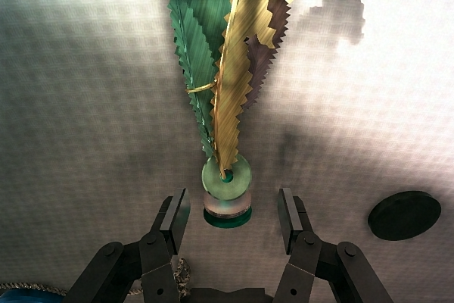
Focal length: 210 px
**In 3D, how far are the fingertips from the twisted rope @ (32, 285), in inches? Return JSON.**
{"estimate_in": 11.3}

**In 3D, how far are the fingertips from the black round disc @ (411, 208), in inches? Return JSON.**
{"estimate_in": 6.2}

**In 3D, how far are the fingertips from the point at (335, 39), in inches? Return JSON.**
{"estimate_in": 4.7}

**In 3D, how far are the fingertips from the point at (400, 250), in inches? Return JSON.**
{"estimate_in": 8.0}

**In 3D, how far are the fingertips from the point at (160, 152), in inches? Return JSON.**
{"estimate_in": 2.6}

